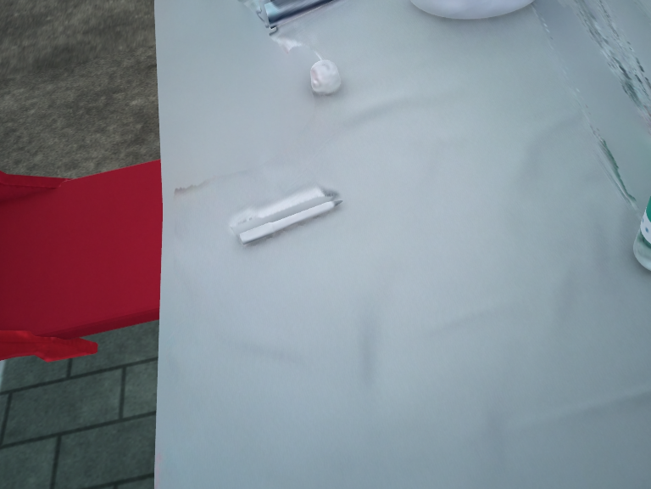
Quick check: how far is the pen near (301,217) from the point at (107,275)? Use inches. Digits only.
18.5

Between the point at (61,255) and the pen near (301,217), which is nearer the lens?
pen near (301,217)

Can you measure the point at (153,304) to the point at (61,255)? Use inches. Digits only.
9.5

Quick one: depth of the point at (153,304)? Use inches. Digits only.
40.8

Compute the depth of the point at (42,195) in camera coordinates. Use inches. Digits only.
50.2

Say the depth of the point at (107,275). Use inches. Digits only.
43.2

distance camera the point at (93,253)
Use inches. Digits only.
44.9

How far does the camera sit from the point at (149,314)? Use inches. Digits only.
40.9

